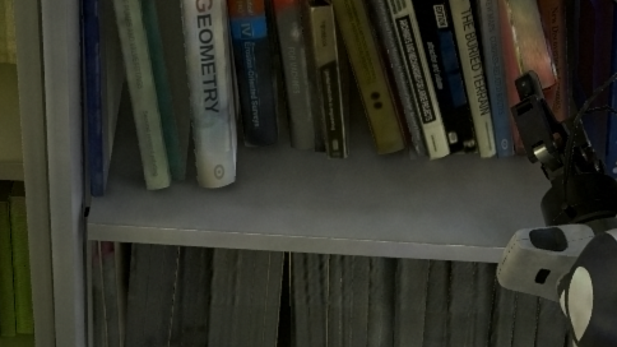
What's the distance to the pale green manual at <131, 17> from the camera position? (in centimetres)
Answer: 112 centimeters
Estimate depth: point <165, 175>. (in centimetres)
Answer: 124 centimeters
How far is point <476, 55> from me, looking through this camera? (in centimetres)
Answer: 125 centimeters
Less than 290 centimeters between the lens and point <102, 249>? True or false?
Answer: True
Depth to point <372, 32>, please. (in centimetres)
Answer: 123 centimeters
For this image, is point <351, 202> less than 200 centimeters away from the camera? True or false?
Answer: True
